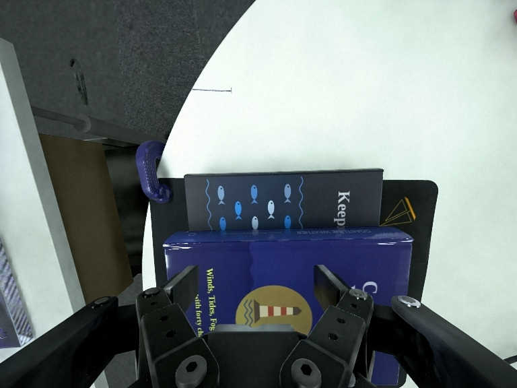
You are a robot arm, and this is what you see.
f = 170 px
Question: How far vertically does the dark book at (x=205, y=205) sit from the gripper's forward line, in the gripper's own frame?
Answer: Up by 2.0 inches.

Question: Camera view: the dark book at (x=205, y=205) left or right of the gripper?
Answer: Left.

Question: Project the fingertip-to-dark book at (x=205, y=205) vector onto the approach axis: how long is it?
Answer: Roughly 2.6 inches.

